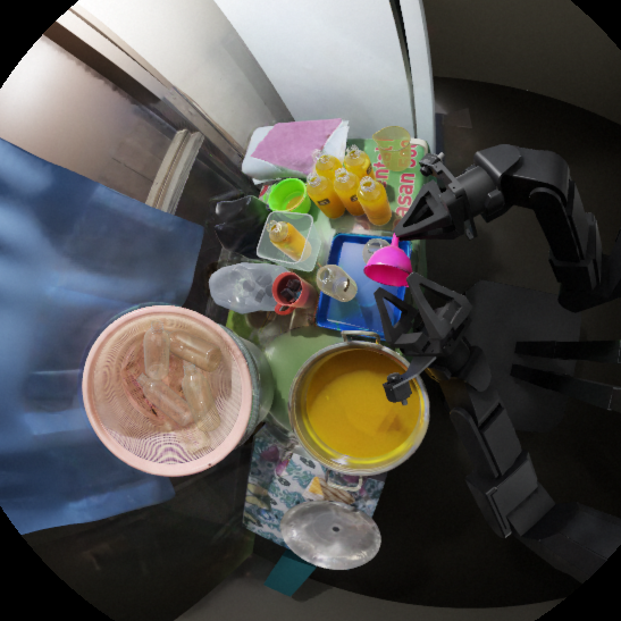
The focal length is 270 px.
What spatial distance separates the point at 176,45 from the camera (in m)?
0.413

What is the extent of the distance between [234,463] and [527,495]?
48.62 inches

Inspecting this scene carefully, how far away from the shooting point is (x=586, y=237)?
22.1 centimetres

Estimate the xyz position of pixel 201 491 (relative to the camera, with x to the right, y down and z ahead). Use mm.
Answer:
(-488, 797, 920)

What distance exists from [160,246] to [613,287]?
909 mm

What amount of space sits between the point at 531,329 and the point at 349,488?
3.188 feet

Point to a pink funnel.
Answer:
[384,268]

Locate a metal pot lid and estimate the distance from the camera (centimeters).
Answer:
[320, 534], 54.7 centimeters

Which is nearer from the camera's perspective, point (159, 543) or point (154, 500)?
point (154, 500)

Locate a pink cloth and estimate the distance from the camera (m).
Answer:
(283, 150), 0.656 m

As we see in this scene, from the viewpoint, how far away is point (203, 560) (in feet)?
3.007

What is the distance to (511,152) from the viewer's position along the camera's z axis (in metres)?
0.211

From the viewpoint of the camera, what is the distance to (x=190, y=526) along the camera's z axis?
0.844 metres

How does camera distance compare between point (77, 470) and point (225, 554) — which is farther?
point (225, 554)

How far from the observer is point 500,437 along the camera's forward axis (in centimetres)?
29.9

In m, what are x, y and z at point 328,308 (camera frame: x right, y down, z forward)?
(0.044, -0.006, 0.650)

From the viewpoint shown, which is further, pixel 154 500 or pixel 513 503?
pixel 154 500

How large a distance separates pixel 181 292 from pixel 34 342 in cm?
41.1

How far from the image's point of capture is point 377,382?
517 millimetres

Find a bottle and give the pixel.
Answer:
(199, 396)

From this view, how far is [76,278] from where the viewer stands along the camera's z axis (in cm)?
39.5
